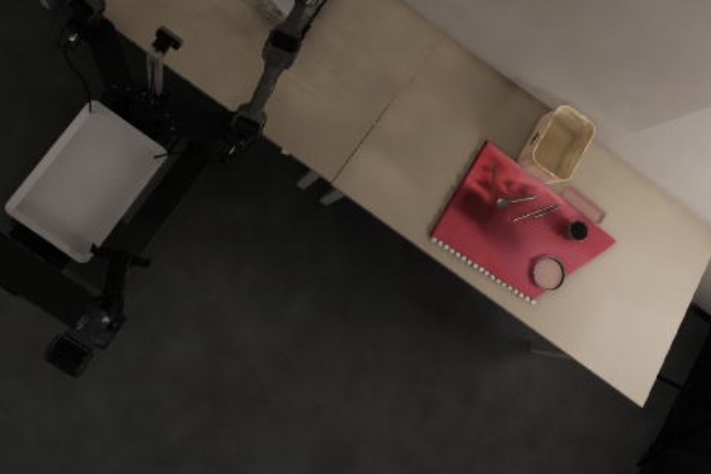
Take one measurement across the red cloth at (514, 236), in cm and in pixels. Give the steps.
Physical span ≈ 38.2 cm
Opposite edges: (486, 274), (551, 190)
Span in the image = sqrt((551 - 486)^2 + (274 - 190)^2) = 106 px
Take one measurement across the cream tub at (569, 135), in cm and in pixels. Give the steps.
Physical span ≈ 26.5 cm
Opposite edges: (538, 179), (576, 111)
Span in the image = sqrt((576 - 538)^2 + (179 - 111)^2) = 78 px
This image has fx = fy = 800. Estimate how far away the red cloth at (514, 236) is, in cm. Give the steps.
Distance from the camera = focal length * physical span / span in the image = 800 * 38.2 / 106 = 288.3 cm
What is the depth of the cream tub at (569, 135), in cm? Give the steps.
Distance from the camera = focal length * physical span / span in the image = 800 * 26.5 / 78 = 271.8 cm
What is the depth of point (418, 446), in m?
3.32
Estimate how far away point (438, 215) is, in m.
2.72
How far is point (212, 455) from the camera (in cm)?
314.1
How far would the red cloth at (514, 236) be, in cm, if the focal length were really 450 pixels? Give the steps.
Distance from the camera = focal length * physical span / span in the image = 450 * 38.2 / 106 = 162.2 cm
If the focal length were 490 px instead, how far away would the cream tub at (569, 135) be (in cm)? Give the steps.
Distance from the camera = focal length * physical span / span in the image = 490 * 26.5 / 78 = 166.5 cm
